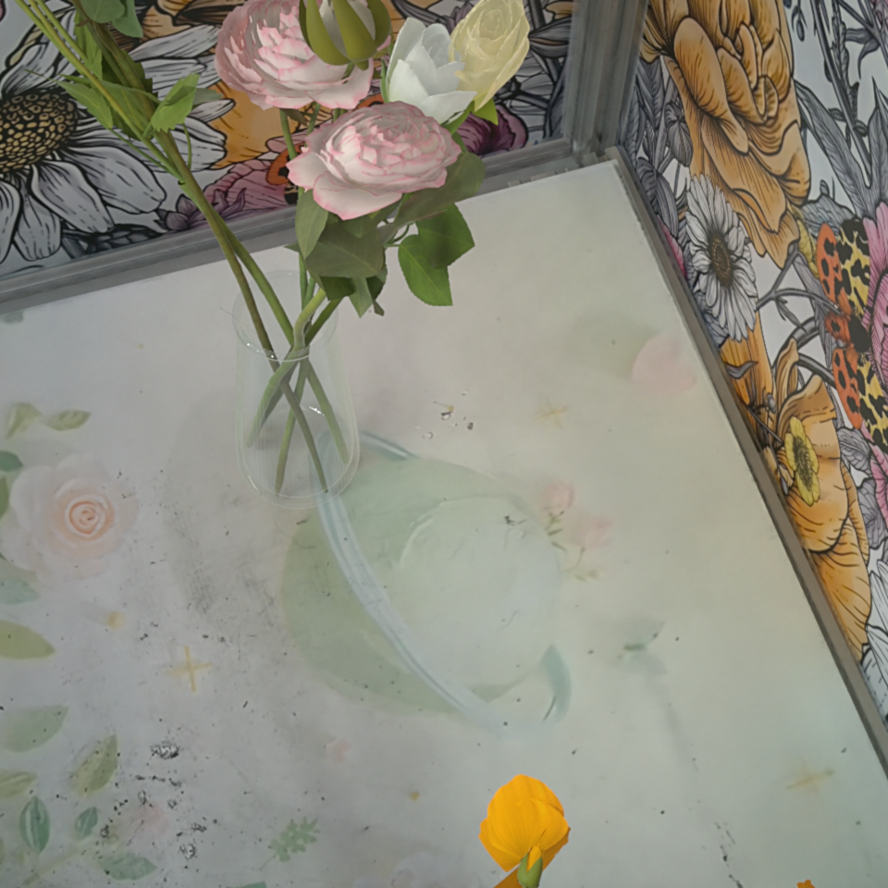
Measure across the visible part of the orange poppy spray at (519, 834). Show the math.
Physical size ≈ 5.0 cm
Endpoints: (499, 866), (550, 789)
Apparent size = √((550 - 499)² + (866 - 789)²) = 92 px
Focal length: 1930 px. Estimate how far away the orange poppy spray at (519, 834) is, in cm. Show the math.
Depth = focal length × physical size / apparent size = 1930 × 5.0 / 92 = 104.9 cm
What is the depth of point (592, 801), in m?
1.301
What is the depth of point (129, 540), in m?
1.363
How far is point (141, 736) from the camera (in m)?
1.297
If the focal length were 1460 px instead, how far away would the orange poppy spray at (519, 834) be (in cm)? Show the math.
Depth = focal length × physical size / apparent size = 1460 × 5.0 / 92 = 79.3 cm
